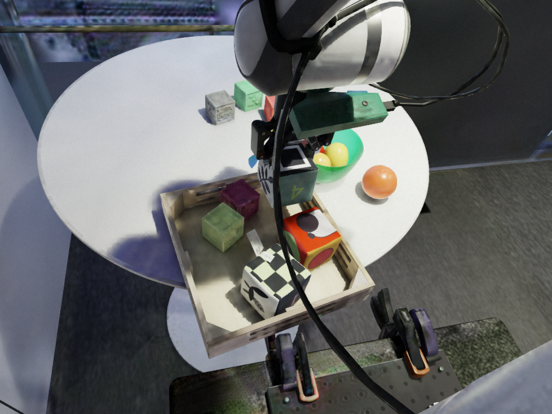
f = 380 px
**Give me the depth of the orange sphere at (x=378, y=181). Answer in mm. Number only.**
766

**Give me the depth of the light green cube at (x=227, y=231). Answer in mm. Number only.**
645

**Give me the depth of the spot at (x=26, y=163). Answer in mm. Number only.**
1441

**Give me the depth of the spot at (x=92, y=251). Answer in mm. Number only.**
1851

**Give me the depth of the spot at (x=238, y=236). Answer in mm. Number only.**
699

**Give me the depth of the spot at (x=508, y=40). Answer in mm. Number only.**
404

